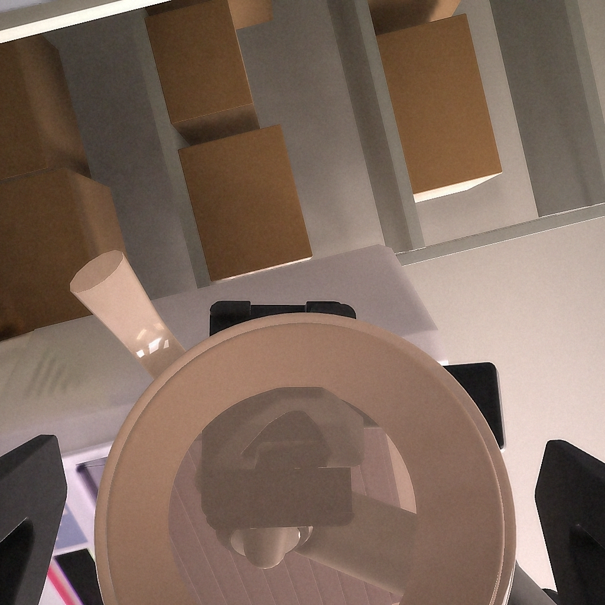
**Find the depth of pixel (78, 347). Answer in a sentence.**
Pixel (78, 347) sits 1.5m from the camera.

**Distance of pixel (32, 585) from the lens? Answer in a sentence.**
The range from the camera to pixel (32, 585) is 0.1m.

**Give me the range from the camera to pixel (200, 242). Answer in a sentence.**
Along the camera's viewing axis, pixel (200, 242) is 1.8m out.

